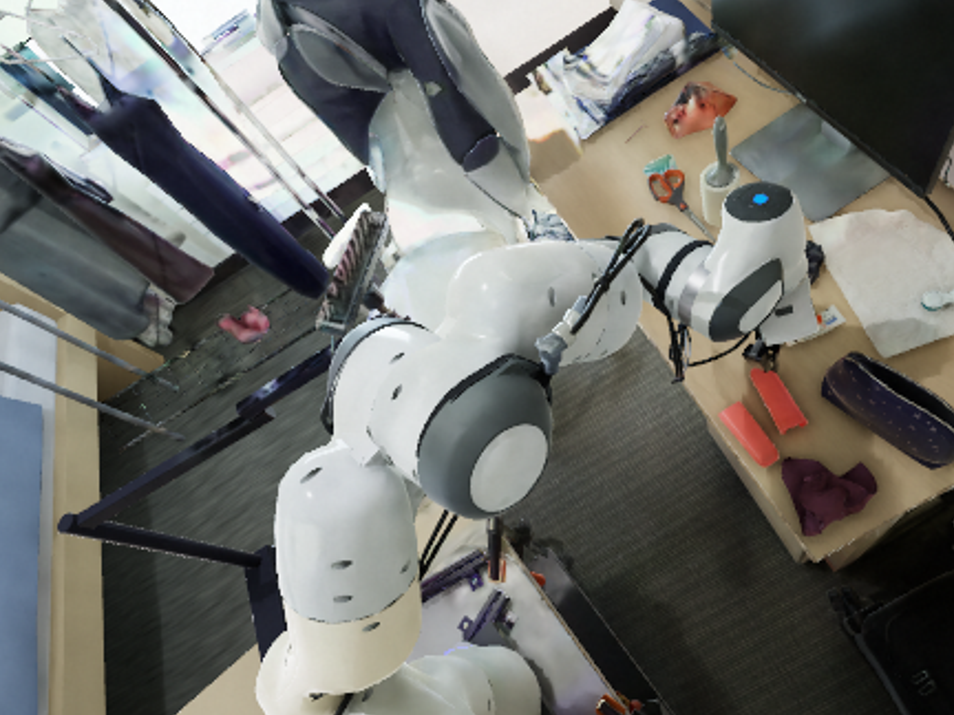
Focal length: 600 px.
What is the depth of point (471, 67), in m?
1.083
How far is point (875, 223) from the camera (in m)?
1.021
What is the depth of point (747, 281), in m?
0.647
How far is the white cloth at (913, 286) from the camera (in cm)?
102.7
